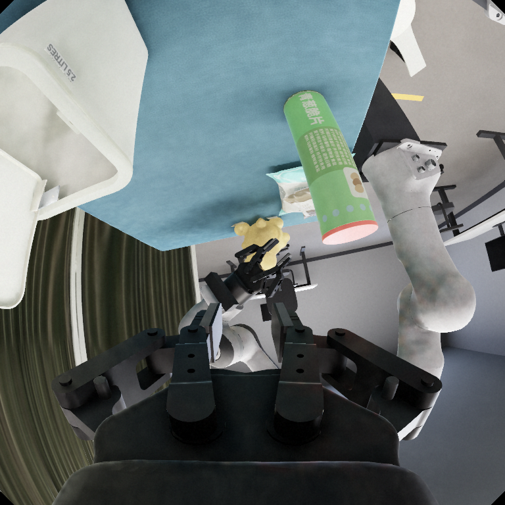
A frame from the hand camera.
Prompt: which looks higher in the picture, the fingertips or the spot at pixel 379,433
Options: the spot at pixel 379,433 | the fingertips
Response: the fingertips

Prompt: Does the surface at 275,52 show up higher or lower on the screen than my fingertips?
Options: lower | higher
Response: higher

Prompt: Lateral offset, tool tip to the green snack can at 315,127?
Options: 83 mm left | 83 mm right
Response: 83 mm right

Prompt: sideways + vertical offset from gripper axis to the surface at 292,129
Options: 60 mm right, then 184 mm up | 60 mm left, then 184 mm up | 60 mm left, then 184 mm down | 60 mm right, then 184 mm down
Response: 60 mm right, then 184 mm up

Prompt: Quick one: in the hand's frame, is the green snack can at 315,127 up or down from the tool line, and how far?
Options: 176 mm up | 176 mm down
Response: 176 mm up

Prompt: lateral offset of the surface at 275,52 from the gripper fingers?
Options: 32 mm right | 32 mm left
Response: 32 mm right

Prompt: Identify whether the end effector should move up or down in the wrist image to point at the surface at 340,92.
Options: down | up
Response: up

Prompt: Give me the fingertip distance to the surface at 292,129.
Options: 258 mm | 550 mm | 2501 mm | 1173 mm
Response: 258 mm

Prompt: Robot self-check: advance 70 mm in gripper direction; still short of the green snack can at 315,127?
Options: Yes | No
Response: Yes

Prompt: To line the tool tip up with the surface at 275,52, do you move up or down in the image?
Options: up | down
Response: up

